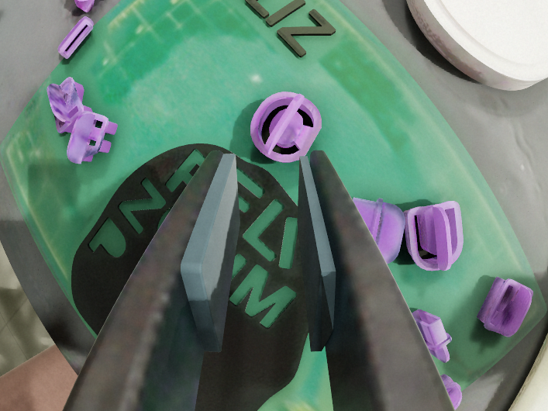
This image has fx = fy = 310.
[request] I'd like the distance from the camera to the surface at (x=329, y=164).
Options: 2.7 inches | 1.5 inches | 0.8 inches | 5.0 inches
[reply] 2.7 inches
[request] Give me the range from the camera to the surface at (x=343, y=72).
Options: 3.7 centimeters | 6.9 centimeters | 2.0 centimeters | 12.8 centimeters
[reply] 12.8 centimeters
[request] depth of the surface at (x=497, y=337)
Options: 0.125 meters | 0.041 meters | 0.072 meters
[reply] 0.125 meters
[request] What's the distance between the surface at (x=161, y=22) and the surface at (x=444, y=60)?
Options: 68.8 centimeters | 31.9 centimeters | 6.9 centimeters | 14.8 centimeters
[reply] 14.8 centimeters
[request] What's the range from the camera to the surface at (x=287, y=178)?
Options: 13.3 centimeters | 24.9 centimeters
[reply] 13.3 centimeters
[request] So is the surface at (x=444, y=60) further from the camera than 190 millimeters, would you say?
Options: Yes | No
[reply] No
